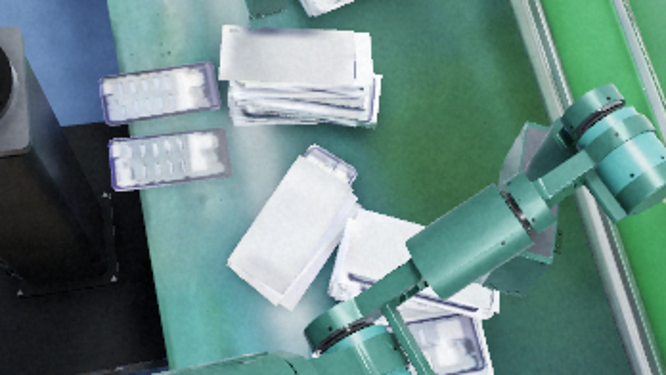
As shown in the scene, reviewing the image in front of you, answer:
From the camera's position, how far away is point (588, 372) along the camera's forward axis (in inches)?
43.34

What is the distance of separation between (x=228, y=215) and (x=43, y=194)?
0.796 ft

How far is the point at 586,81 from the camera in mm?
1141

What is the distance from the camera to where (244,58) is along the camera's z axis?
1098 millimetres

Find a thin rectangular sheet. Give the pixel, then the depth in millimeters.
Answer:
(299, 64), 1099 millimeters

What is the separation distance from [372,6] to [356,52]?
16.7cm

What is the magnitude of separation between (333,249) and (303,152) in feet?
0.493

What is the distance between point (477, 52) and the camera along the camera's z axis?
4.091 ft

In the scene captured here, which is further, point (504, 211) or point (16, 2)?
point (16, 2)

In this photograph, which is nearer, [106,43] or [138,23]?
[138,23]

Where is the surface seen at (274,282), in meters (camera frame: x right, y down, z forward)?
(-0.077, 0.125, 1.060)

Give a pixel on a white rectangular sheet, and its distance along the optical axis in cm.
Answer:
[293, 238], 108.3 cm

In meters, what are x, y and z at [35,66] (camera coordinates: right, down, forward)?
(-0.722, -0.295, 1.969)

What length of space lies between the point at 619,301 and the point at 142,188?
2.259ft

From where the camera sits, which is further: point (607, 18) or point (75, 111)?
point (75, 111)

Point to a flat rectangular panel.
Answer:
[134, 96]

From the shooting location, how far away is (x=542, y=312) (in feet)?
3.678

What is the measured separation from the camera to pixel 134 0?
3.956 feet

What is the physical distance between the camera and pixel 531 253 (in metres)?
0.732

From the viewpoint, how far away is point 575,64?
1166mm
